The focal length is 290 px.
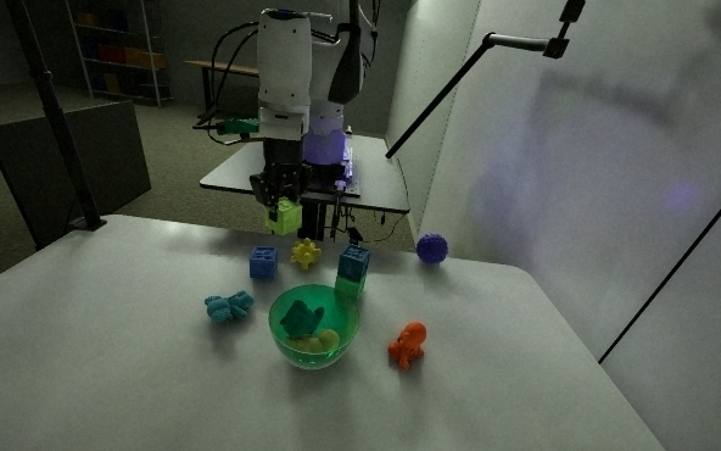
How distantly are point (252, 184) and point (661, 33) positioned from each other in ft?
2.677

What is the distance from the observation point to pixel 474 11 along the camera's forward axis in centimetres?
157.8

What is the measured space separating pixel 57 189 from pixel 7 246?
390 mm

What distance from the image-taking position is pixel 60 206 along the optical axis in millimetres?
1527

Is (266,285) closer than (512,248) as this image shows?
Yes

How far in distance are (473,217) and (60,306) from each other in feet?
4.246

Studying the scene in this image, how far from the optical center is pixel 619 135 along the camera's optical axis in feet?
2.063

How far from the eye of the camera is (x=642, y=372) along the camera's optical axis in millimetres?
525

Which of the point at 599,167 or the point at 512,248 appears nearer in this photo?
the point at 599,167

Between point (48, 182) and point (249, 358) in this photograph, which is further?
point (48, 182)

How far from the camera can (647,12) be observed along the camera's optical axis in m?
0.601

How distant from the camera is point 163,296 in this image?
579 mm

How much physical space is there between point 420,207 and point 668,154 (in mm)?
1671

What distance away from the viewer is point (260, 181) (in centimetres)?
51.4

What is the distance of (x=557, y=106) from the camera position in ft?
2.734

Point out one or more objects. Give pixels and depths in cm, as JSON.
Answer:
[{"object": "dark blue cube", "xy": [350, 262], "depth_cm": 61.1}, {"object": "dark green toy", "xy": [311, 321], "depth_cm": 51.3}, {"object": "lime cube", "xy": [284, 226], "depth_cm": 58.8}, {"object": "light blue toy", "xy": [224, 305], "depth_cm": 53.7}, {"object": "yellow toy", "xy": [308, 255], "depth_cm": 68.9}, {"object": "orange toy", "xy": [402, 351], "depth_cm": 52.1}]

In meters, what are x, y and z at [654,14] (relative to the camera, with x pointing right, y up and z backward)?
(0.572, 0.411, -0.586)

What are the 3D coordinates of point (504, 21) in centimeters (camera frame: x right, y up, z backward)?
(58.7, 83.1, -121.4)
